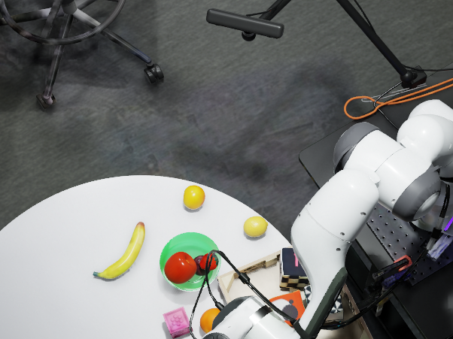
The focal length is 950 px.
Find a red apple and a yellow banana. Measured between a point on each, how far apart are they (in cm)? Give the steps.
Red apple: pixel (174, 267), depth ≈ 233.3 cm
Yellow banana: pixel (125, 263), depth ≈ 241.7 cm
Difference in the image plane ≈ 12.8 cm
Depth difference = 241.7 − 233.3 = 8.4 cm
Distance = √(difference in the image plane² + depth difference²) = √(12.8² + 8.4²) = 15.3 cm
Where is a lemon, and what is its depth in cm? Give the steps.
Pixel: (260, 227)
Opposite edges: (243, 226), (267, 226)
Apparent size = 267 − 243 = 24 px
Real size ≈ 6.3 cm
Distance = focal length × real size / apparent size = 950 × 6.3 / 24 = 249.4 cm
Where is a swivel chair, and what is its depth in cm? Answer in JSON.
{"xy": [44, 98], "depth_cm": 338.3}
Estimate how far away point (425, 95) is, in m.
2.512
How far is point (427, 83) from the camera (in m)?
2.530
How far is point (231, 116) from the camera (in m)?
3.398
